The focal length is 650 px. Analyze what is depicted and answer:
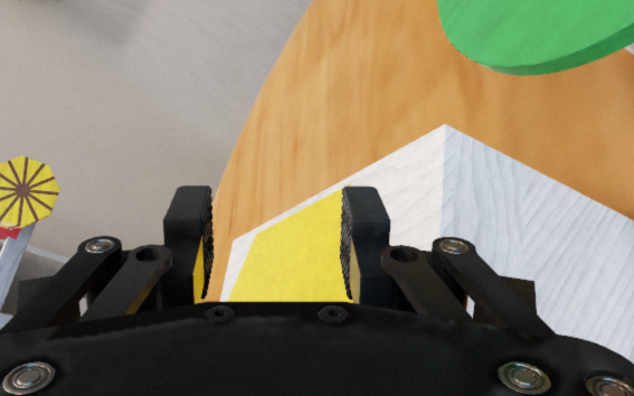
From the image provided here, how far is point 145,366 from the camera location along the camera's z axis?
0.266 feet

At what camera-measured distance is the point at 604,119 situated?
25.0 cm

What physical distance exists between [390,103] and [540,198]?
200mm

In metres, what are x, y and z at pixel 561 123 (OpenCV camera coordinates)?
(0.099, -0.031, 0.267)

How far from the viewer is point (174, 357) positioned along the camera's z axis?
0.272 feet

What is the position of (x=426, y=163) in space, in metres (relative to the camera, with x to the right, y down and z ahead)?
(0.031, -0.010, 0.189)

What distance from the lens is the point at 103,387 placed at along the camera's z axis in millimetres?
77

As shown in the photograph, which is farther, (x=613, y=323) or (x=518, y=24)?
(x=613, y=323)

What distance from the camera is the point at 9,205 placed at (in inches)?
10.30

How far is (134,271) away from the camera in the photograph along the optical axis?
0.355 feet

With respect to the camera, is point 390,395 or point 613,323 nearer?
point 390,395

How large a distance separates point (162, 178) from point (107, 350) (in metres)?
1.059

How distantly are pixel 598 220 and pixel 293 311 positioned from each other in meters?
0.153

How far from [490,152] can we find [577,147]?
3.11 inches

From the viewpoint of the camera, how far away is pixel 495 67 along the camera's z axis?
174mm

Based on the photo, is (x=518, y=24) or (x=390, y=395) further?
(x=518, y=24)

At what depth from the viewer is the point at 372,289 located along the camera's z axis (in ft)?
0.384
